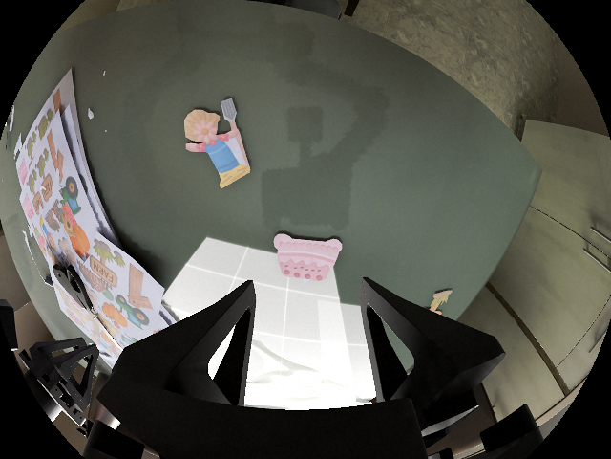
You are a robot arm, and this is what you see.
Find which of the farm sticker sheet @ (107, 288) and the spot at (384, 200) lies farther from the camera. the farm sticker sheet @ (107, 288)
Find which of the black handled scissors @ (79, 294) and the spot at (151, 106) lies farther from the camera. the black handled scissors @ (79, 294)
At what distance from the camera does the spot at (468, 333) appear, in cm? 4.4 cm
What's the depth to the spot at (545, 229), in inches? 20.5 in
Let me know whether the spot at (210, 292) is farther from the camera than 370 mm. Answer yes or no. no
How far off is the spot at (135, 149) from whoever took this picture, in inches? 4.6 in
